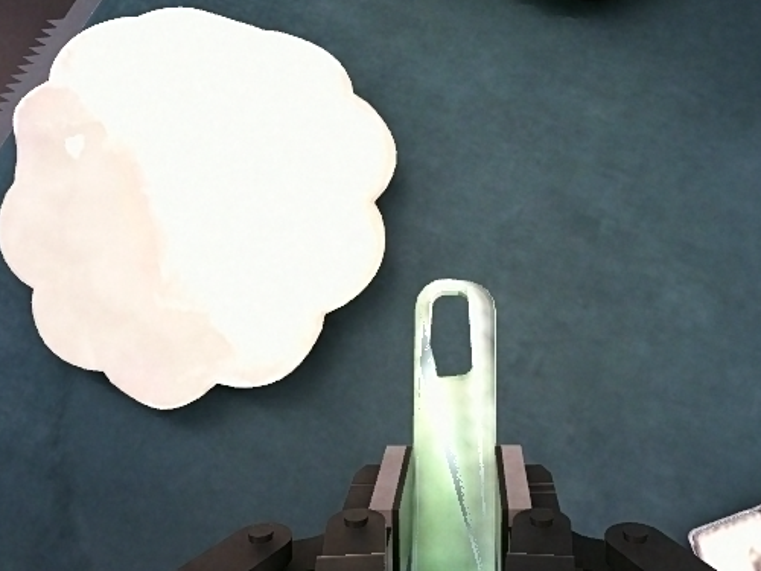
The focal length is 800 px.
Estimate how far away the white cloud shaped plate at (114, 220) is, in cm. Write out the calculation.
True size ≈ 16.5 cm
Edge pixels: (165, 409), (223, 16)
Size in pixels = √((223 - 165)² + (409 - 16)²) = 397 px
Depth = focal length × true size / size in pixels = 800 × 16.5 / 397 = 33.2 cm
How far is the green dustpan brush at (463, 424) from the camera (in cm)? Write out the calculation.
True size ≈ 2.1 cm
Edge pixels: (413, 424), (494, 424)
Size in pixels = 494 - 413 = 81 px
Depth = focal length × true size / size in pixels = 800 × 2.1 / 81 = 20.7 cm
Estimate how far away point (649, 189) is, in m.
0.353
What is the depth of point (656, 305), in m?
0.337
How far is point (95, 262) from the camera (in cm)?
31.7
